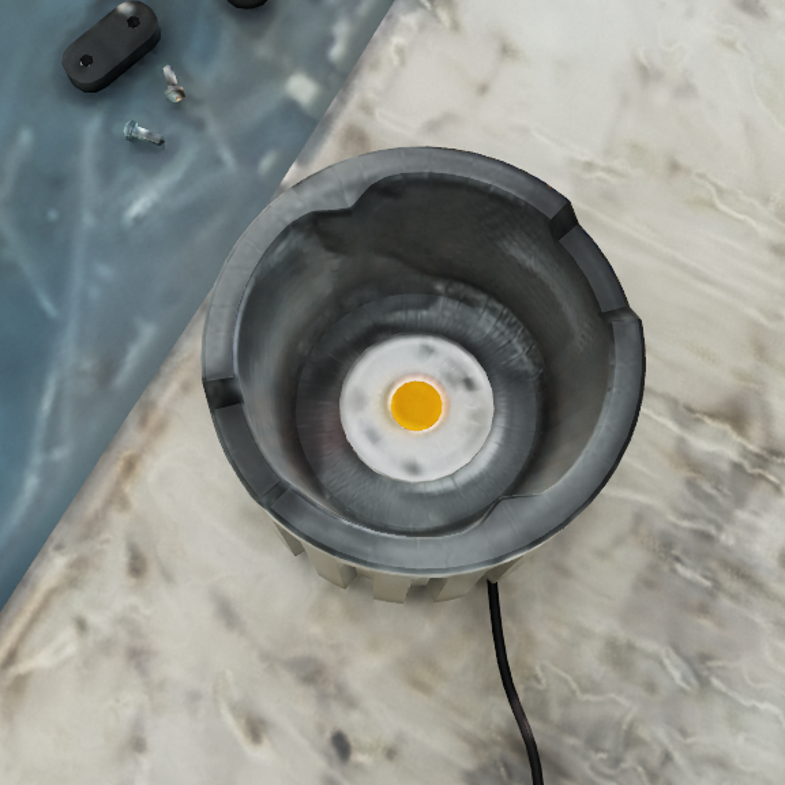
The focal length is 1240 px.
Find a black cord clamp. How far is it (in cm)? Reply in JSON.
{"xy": [128, 33], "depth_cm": 24.2}
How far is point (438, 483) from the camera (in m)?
0.20
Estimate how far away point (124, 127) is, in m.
0.24
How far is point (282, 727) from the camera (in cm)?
21.1
